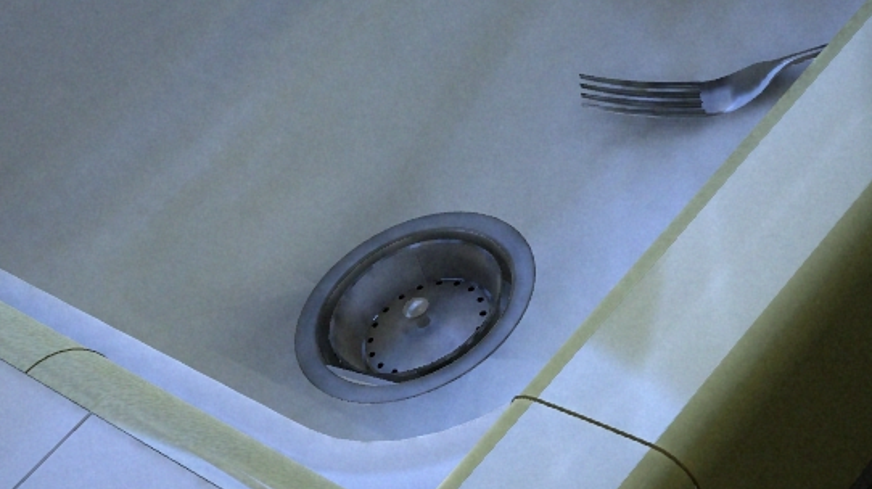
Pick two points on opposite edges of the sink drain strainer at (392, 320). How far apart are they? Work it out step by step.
True size ≈ 10.5 cm
Edge pixels: (304, 373), (525, 241)
Size in pixels = √((525 - 304)² + (373 - 241)²) = 257 px
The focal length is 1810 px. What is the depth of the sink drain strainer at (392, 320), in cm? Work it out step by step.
Distance from the camera = focal length · true size / size in pixels = 1810 · 10.5 / 257 = 73.9 cm
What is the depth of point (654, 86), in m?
0.77
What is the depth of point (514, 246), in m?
0.74
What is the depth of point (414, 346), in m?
0.74
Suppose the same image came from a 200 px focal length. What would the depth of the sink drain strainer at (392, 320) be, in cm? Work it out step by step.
Distance from the camera = focal length · true size / size in pixels = 200 · 10.5 / 257 = 8.2 cm
